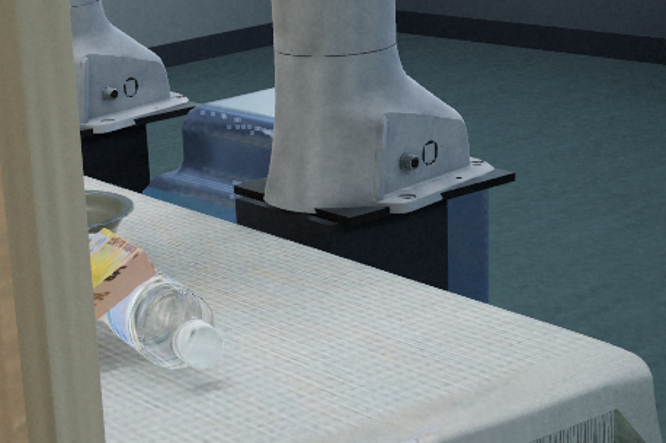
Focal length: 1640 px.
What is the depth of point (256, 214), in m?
1.542
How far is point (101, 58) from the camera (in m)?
1.877
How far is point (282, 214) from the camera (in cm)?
150.7
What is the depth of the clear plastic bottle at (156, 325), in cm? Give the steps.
Physical size ≈ 5.6 cm
Edge pixels: (137, 351), (185, 286)
Size in the image = √((185 − 137)² + (351 − 286)²) = 81 px
Depth = focal length × physical size ÷ size in the image = 1640 × 5.6 ÷ 81 = 113.4 cm
